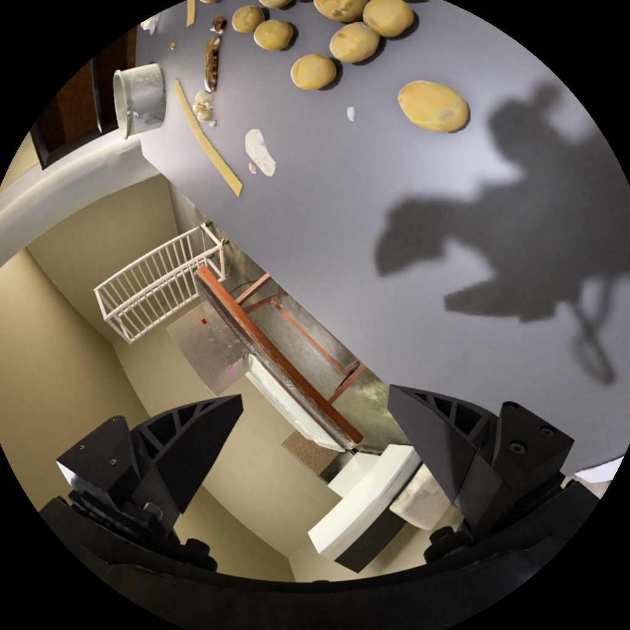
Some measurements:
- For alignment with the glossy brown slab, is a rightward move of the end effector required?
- no
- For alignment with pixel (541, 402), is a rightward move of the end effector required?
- yes
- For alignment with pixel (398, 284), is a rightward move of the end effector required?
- yes
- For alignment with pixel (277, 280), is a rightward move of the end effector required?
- no
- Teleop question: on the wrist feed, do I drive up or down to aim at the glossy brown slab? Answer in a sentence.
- In the wrist camera image, pointing straight at the glossy brown slab requires the gripper to move up.
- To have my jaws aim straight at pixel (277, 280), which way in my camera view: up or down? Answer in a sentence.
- Aiming the end effector at pixel (277, 280) requires, in the camera image, a move up.
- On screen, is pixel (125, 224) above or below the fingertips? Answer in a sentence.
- Pixel (125, 224) appears above the fingertips in the shot.
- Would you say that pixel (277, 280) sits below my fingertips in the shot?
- No.
